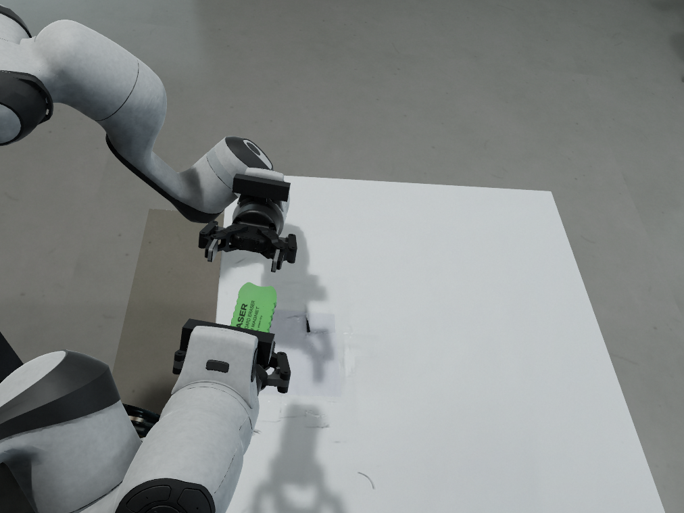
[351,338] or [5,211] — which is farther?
[5,211]

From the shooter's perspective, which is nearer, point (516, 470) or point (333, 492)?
point (333, 492)

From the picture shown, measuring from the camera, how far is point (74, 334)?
1798mm

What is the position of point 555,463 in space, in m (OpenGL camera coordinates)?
(0.381, -0.370, -1.013)

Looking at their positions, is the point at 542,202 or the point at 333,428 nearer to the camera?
the point at 333,428

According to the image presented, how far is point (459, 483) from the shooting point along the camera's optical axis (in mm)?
968

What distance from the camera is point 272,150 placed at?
2393 mm

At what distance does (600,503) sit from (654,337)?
4.446ft

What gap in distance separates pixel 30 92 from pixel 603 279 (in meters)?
2.121

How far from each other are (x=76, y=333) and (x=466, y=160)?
5.631 ft

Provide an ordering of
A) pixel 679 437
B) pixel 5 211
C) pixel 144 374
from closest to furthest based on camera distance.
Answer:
1. pixel 144 374
2. pixel 679 437
3. pixel 5 211

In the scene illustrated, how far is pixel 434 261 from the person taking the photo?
1.236m

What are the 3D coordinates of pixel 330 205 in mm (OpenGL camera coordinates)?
(-27, 116, -1285)

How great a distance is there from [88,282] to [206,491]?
65.70 inches

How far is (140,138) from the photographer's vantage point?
2.790ft

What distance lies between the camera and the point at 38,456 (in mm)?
435

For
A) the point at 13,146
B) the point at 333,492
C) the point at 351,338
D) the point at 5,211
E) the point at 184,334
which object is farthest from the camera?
the point at 13,146

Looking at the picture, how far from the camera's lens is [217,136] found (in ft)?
7.854

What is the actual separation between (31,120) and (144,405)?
118.0cm

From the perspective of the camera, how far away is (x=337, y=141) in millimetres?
2482

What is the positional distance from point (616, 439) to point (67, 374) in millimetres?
978

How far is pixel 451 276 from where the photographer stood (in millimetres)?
1219

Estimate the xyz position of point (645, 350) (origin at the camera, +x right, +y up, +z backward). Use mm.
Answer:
(1112, -344, -2084)
